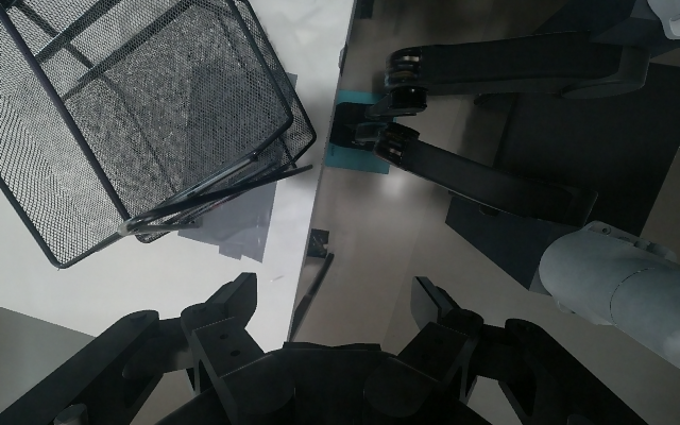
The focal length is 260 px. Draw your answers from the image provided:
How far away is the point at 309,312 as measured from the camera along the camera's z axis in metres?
1.347

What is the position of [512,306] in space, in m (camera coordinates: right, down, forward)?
(0.791, 0.431, 1.201)

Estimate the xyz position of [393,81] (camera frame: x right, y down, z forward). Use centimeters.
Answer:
(12.7, -31.0, 62.0)

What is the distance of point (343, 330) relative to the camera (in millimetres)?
1338

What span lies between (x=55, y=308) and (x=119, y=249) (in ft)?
0.803

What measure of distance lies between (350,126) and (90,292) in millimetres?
975

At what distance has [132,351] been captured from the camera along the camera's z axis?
0.080m

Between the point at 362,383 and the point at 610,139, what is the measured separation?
914 mm

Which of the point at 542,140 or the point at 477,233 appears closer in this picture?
the point at 542,140

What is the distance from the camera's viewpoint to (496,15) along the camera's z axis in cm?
102.0

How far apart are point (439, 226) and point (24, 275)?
1.312 metres

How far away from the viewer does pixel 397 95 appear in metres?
0.633

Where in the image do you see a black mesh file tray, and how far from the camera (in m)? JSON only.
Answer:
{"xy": [198, 202], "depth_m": 0.277}

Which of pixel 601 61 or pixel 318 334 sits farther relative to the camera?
pixel 318 334

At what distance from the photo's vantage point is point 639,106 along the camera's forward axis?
0.632m

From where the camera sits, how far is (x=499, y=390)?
127.8cm

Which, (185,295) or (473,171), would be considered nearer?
(185,295)

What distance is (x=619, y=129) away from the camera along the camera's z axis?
2.116 ft
